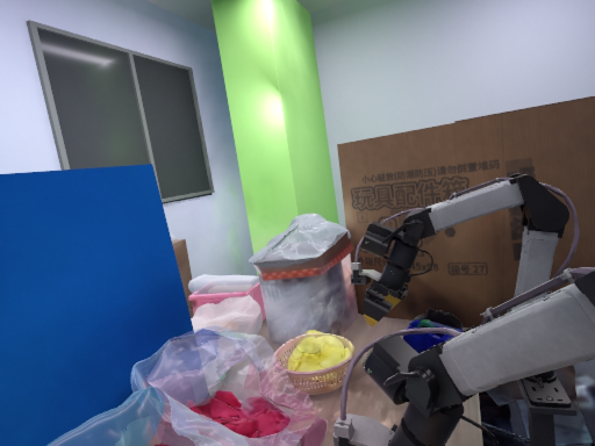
**Question:** distance from camera to point [431, 227]? Tell me briefly.
**Answer:** About 824 mm from the camera.

**Question:** Quick one: depth of the plastic bag seen at [302, 246]? Tell me briefly.
**Answer:** Its depth is about 1177 mm.

**Question:** Compute the depth of point [581, 424] in camera coordinates. Tell me briefly.
**Answer:** That's 1099 mm.

**Question:** Is the yellow foam slices seen at [316, 346] less than 410 mm from the camera?
**Answer:** No

